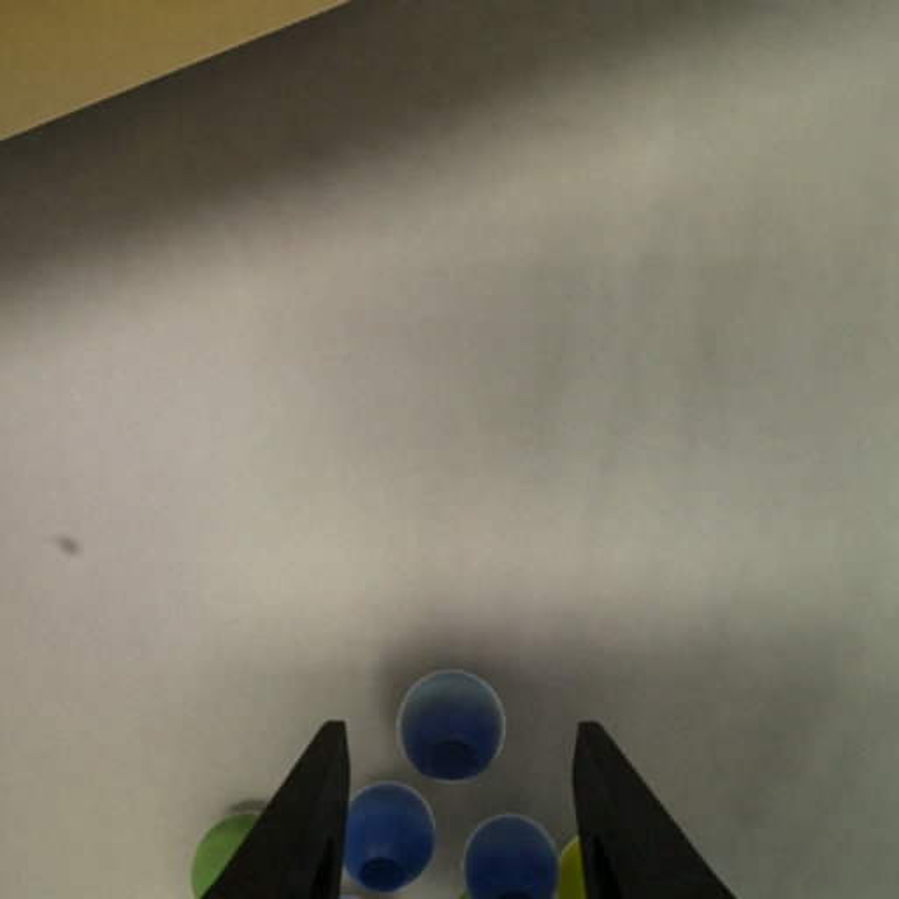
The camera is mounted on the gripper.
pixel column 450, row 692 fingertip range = 8 mm.
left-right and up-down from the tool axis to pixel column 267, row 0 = Left 20 mm, up 101 mm.
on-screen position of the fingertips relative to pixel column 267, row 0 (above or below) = Below.
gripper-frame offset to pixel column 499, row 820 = Right 8 mm, down 32 mm, forward 8 mm.
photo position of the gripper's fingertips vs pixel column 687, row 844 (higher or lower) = Higher.
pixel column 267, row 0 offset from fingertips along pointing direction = 9 mm.
